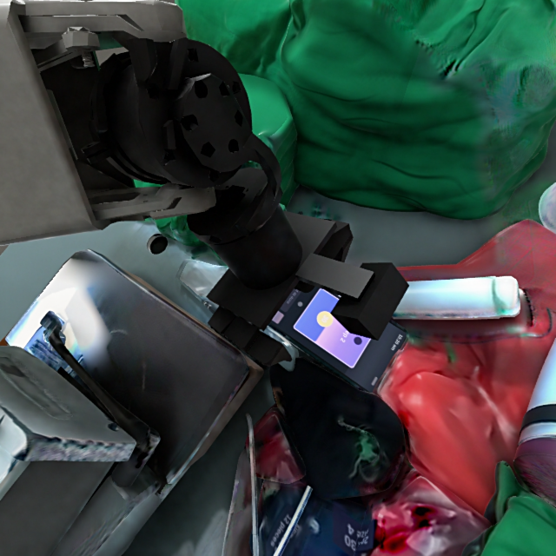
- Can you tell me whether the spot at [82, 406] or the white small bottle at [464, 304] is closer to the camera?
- Between the spot at [82, 406] and the white small bottle at [464, 304], the lens is nearest to the spot at [82, 406].
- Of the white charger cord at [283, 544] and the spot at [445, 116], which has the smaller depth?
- Weighing the white charger cord at [283, 544] against the spot at [445, 116] for camera distance, the nearer is the white charger cord at [283, 544].
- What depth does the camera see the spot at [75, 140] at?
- Seen from the camera, the spot at [75, 140] lies at a depth of 19.5 cm.
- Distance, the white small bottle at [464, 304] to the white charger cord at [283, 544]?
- The straight-line distance between the white small bottle at [464, 304] and the white charger cord at [283, 544] is 23.8 cm.
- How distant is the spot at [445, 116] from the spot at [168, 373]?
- A string stretched from the spot at [168, 373] to the spot at [445, 116] would measure 33.7 cm.
